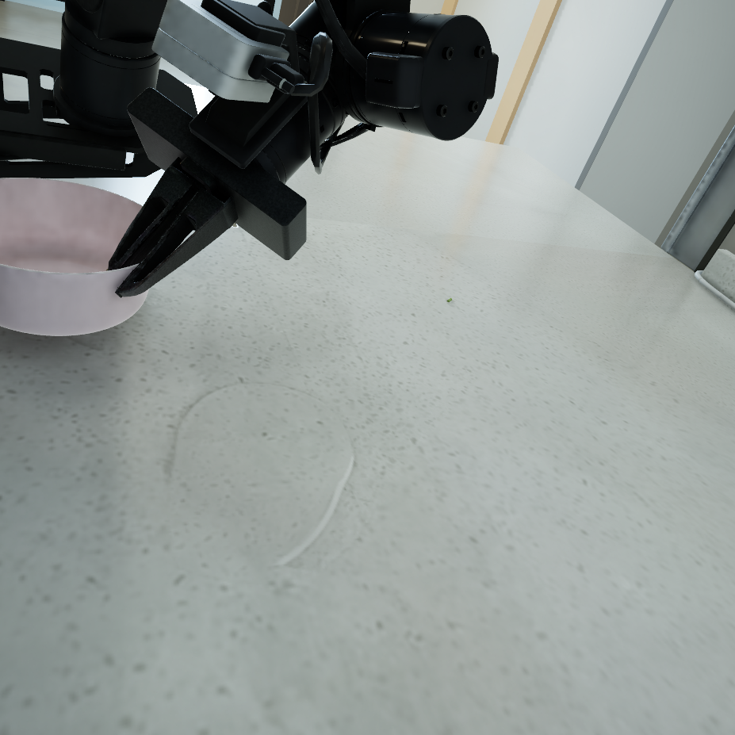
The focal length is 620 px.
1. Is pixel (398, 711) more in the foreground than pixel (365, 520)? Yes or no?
yes
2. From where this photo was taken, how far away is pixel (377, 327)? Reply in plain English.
18.2 in from the camera.
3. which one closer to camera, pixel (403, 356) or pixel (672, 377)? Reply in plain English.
Pixel (403, 356), by the look of it.
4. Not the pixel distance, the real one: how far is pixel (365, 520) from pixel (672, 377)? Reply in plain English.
Looks like 13.9 in.
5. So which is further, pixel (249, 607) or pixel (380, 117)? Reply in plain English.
The more distant is pixel (380, 117).
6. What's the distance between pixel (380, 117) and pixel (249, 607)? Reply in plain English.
It comes to 9.6 in.
